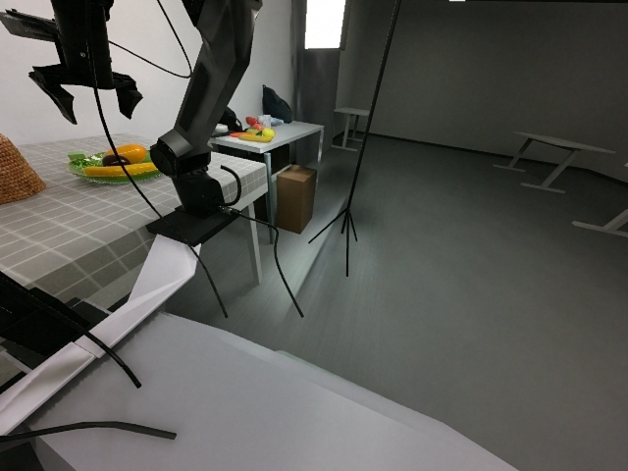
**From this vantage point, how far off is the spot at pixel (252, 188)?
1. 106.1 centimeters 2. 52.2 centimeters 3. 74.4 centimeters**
3. 74.4 centimeters

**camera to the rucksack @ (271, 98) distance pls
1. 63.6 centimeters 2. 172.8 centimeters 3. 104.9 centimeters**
2. 172.8 centimeters

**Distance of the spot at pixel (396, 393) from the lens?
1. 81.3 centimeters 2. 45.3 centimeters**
1. 81.3 centimeters

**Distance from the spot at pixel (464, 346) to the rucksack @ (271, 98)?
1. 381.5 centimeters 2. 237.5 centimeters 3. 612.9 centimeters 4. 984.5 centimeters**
2. 237.5 centimeters

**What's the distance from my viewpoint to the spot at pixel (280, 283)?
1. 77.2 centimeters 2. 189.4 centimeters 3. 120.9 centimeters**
3. 120.9 centimeters

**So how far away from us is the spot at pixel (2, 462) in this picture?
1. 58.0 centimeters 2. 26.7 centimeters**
1. 58.0 centimeters

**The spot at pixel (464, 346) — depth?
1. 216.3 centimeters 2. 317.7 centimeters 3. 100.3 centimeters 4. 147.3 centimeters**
3. 100.3 centimeters

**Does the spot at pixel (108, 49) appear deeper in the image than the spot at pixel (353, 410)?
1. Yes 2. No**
1. Yes

